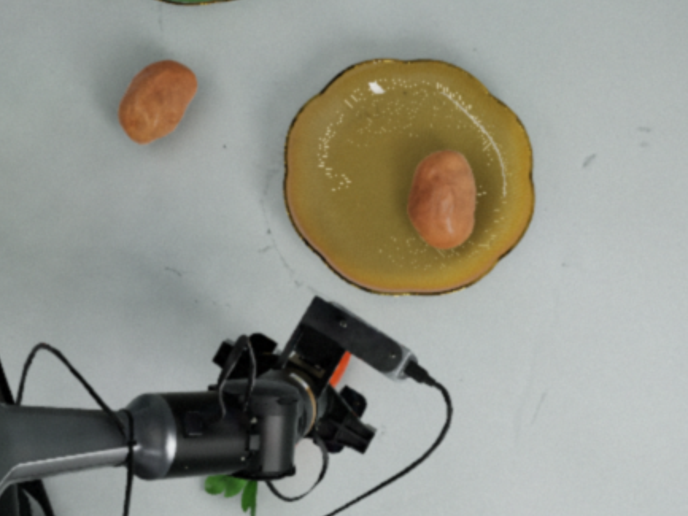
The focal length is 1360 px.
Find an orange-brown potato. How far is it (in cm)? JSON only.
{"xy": [448, 175], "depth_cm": 128.6}
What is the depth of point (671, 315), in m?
1.301
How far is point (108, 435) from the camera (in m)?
0.882
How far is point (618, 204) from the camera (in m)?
1.346
